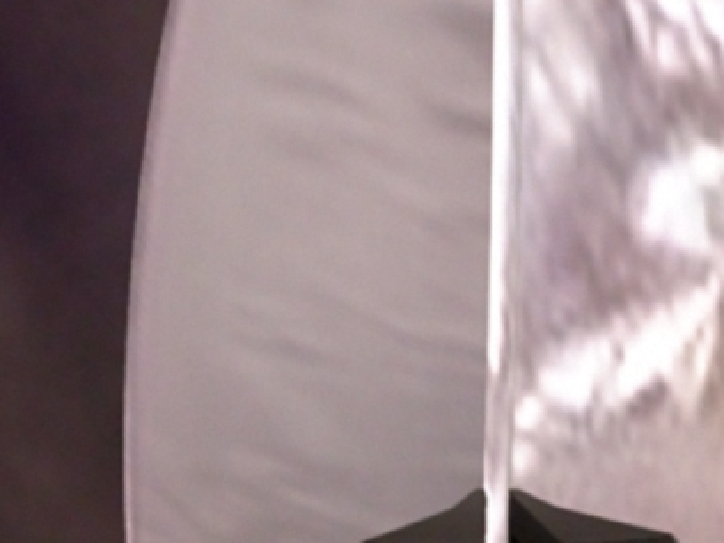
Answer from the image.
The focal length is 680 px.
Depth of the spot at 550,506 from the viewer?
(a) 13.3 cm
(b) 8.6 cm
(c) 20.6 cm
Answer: a
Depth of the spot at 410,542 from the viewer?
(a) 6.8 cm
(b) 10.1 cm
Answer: b
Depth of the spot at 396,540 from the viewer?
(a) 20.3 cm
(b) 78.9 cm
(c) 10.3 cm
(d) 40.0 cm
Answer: c
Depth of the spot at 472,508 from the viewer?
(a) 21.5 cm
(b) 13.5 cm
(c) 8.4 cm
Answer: b
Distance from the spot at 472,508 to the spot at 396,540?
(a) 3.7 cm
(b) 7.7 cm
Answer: a
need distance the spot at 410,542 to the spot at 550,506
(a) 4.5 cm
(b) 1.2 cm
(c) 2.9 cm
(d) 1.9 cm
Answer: a
